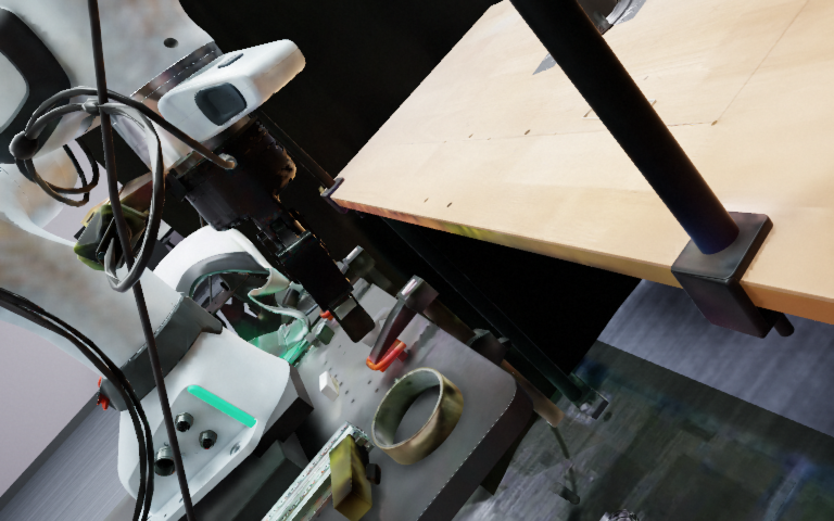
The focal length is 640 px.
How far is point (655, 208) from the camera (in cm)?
50.5
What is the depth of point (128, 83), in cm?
38.8
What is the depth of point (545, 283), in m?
1.707
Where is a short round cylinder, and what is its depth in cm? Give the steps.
Position in the image: (420, 443)
Edges: (385, 452), (446, 377)
Size in the image = sqrt((446 - 385)**2 + (452 - 377)**2) = 97 px
True size ~ 8.0 cm
Depth = focal length * true size / size in the image = 640 * 8.0 / 97 = 52.8 cm
